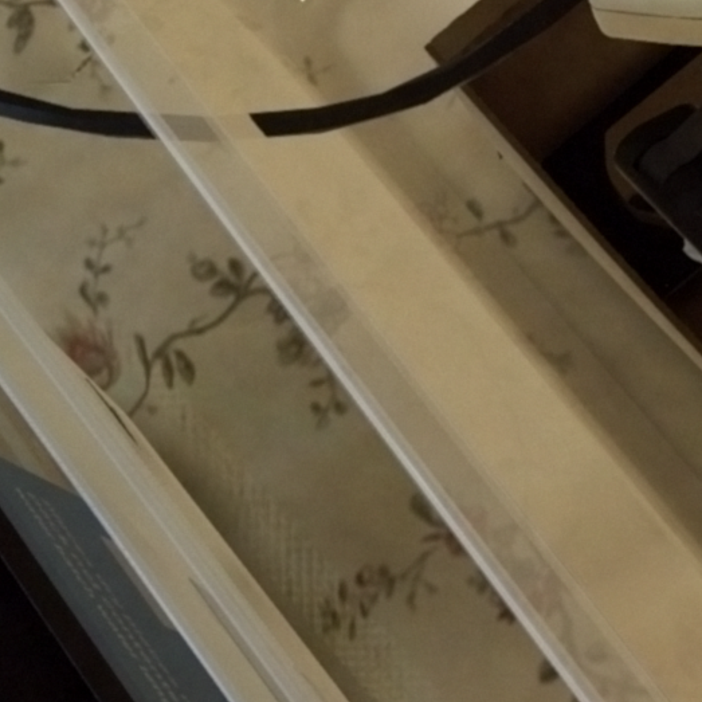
Judge whether point [97, 155] lies more than 40cm away from the camera. Reply YES or NO. YES
Is it point [39, 177] or point [679, 199] that's closer to the camera? Tell me briefly. I'd say point [679, 199].
I need to know which is nearer the camera, point [114, 626] or point [589, 160]. Tell me briefly. Point [114, 626], by the look of it.
Which is nearest the camera out of point [440, 675] and point [136, 399]? Tell me briefly. That's point [440, 675].
